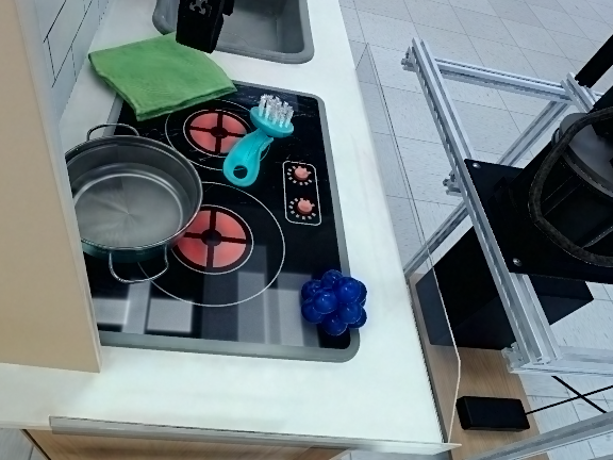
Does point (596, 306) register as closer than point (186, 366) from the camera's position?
No

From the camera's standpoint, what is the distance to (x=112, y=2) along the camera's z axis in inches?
18.09

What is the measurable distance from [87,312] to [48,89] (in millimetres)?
112

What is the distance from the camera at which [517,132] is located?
1.90 m

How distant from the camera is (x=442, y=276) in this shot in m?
1.02

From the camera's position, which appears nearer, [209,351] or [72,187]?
[209,351]

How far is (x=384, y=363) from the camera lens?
300mm

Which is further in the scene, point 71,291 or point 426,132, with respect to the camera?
point 426,132

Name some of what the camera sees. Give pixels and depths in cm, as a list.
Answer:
- blue grapes [340, 294]: 28.1 cm
- silver metal pot [126, 197]: 30.9 cm
- turquoise brush [274, 113]: 38.1 cm
- green cloth [159, 75]: 39.3 cm

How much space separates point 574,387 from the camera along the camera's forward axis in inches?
47.38

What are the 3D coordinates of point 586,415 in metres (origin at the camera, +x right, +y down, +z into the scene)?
(0.690, 0.460, 1.162)

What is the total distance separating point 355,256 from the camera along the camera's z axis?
1.143ft

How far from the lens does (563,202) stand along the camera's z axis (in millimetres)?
385

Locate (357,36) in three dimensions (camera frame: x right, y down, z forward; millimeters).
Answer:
(223, -870, 2021)

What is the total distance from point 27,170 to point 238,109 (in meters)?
0.31

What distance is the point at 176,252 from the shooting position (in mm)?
297

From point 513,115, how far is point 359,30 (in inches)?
30.53

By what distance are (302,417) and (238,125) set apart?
25.1 cm
